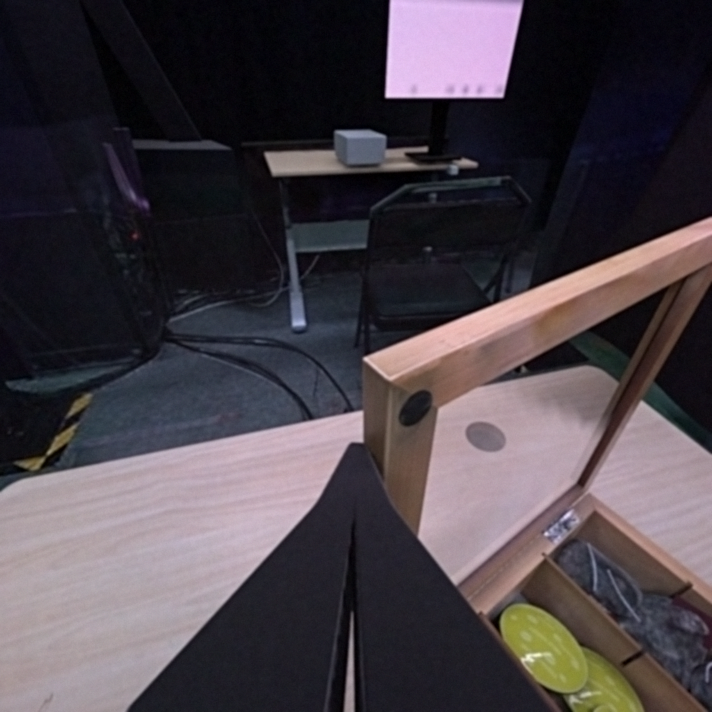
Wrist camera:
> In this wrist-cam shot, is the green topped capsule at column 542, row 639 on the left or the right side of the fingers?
Right.
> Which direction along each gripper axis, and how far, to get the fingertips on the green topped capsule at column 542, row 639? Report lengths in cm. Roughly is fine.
Right: 12 cm, down: 20 cm and forward: 4 cm.
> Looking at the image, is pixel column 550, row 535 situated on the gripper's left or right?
Right.
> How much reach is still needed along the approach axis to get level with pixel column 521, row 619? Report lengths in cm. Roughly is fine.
5 cm.
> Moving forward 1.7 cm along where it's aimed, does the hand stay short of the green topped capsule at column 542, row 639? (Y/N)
Y.
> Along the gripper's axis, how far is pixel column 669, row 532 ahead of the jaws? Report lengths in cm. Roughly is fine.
16 cm.
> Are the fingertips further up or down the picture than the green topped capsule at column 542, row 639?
Up.
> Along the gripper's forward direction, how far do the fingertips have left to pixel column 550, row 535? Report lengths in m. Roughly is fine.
0.10 m.
